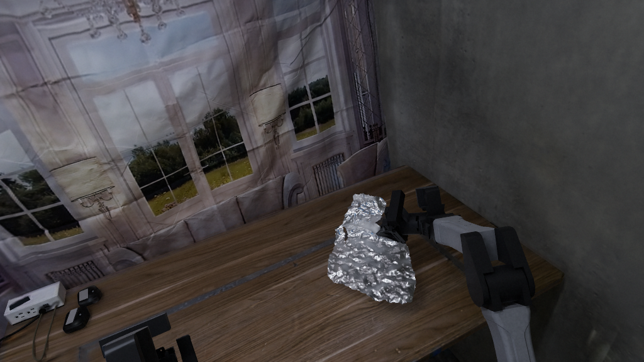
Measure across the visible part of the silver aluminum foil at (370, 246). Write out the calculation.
Real span ≈ 22.4 cm
Endpoints: (335, 239), (409, 255)
Apparent span = sqrt((409 - 335)^2 + (255 - 239)^2) = 76 px
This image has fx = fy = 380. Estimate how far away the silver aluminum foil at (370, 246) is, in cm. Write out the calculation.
Depth = focal length * real span / apparent span = 380 * 22.4 / 76 = 112.0 cm
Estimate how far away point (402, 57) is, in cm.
142.7
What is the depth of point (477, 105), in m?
1.161
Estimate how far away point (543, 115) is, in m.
0.969
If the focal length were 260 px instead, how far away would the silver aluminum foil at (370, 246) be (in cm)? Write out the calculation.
Depth = focal length * real span / apparent span = 260 * 22.4 / 76 = 76.6 cm
